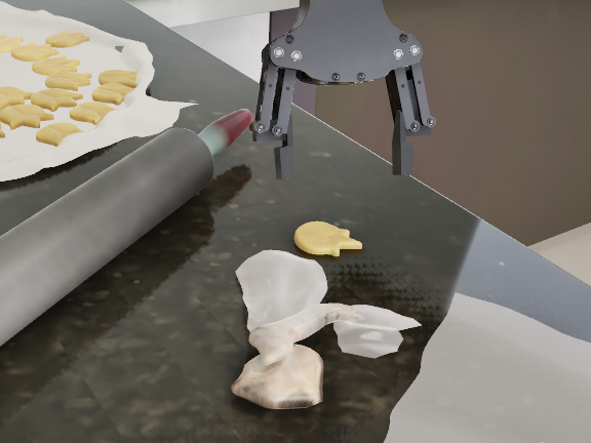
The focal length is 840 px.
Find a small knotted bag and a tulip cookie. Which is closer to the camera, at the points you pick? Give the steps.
Small knotted bag: pixel (274, 309), depth ≈ 47.3 cm
Tulip cookie: pixel (336, 240), depth ≈ 55.9 cm
Comparison: 47.3 < 55.9
Answer: small knotted bag
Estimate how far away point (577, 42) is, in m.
1.802
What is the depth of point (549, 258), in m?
2.172
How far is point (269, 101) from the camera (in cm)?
47.3
